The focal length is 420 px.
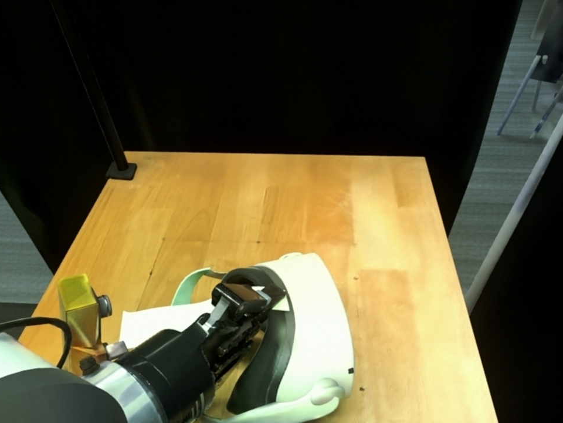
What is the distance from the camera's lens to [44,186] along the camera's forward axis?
967 mm

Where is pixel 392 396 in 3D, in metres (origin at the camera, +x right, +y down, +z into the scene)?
(0.130, 0.215, 0.487)

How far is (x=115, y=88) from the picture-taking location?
805 millimetres

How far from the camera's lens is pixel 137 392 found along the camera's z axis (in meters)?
0.288

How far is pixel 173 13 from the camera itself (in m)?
0.706

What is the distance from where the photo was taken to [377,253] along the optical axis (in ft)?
2.095

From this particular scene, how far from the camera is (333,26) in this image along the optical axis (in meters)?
0.700

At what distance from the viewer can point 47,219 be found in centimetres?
103.1

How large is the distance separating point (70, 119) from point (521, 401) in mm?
1149

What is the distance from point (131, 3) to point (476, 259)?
1.539 metres

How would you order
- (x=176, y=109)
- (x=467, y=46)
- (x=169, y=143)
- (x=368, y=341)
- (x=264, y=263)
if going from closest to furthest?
(x=264, y=263), (x=368, y=341), (x=467, y=46), (x=176, y=109), (x=169, y=143)

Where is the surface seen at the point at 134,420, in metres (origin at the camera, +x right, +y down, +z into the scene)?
(-0.096, 0.137, 0.278)

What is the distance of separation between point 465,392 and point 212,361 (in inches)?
12.21

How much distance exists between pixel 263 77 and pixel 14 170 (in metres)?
0.583

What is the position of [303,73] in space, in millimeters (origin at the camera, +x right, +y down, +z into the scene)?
(40, -250, 763)

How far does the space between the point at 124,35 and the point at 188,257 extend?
40.5 centimetres

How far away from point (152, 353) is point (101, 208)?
47.7 centimetres

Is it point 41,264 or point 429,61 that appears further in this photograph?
point 41,264

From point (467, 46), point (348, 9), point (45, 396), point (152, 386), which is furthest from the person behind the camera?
point (467, 46)

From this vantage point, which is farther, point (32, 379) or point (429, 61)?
point (429, 61)

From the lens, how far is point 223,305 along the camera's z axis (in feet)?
1.158

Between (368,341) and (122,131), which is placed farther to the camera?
(122,131)

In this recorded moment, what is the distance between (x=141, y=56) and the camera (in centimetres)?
76.1
